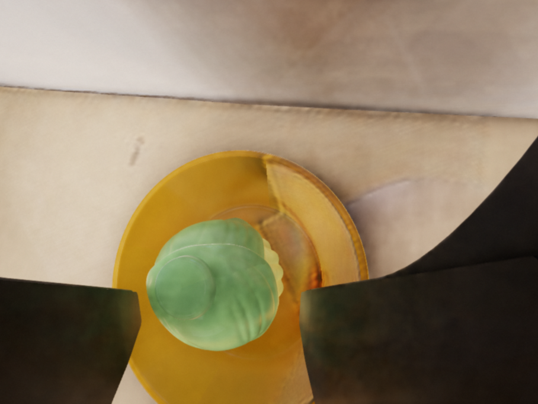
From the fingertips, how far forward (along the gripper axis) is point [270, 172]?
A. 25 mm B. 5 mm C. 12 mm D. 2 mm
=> A
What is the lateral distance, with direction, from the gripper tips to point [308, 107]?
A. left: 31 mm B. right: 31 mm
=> B
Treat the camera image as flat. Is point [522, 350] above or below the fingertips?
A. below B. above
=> A
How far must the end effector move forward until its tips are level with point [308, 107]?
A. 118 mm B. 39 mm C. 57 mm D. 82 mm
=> C
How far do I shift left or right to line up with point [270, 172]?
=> right: 15 mm
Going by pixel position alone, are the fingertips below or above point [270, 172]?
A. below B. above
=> A
